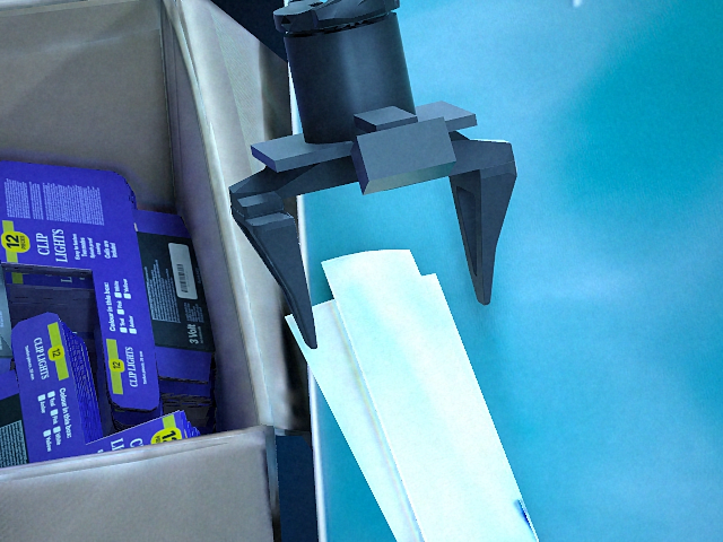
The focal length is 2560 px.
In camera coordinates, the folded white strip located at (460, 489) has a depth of 123 cm.
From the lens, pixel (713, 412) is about 127 cm away.
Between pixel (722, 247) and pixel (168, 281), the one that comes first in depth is pixel (722, 247).
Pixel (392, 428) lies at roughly 126 cm from the camera.
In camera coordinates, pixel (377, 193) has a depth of 139 cm.
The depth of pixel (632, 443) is 126 cm.
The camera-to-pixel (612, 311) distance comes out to 132 cm.
